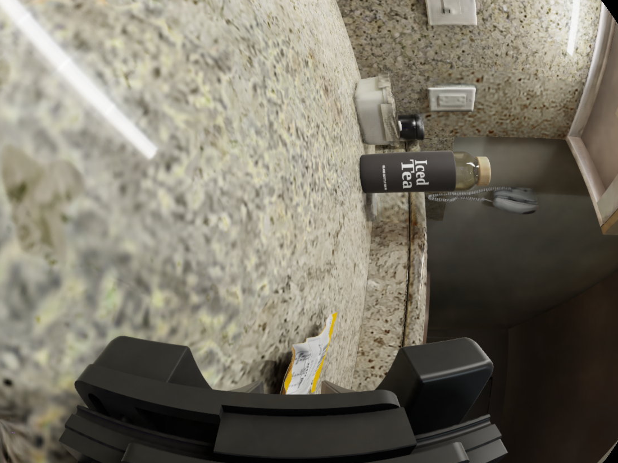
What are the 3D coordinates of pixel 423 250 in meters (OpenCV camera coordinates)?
(0.222, 0.036, 0.484)

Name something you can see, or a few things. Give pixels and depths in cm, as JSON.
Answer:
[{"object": "food container", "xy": [368, 104], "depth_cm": 41.7}, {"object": "bottle", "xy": [409, 170], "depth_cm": 40.2}]

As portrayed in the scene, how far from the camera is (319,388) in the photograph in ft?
0.835

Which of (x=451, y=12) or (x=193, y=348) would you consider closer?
(x=193, y=348)

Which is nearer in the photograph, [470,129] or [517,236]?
[470,129]

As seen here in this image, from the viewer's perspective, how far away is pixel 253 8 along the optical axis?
0.134 m

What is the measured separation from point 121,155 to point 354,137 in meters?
0.383

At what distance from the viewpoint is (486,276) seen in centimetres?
147.6

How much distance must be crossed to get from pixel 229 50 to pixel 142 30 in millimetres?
58

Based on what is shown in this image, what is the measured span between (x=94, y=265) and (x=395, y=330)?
47.0 centimetres

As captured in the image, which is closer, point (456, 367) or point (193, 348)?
point (456, 367)

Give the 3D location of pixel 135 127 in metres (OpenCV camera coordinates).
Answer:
(-0.059, -0.036, 0.073)

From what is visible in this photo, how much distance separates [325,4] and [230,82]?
1.066 ft

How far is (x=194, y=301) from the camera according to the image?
0.332ft

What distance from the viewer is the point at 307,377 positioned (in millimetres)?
168

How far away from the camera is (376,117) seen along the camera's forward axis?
433mm

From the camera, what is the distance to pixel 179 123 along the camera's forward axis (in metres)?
0.092

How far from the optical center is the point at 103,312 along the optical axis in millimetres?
62
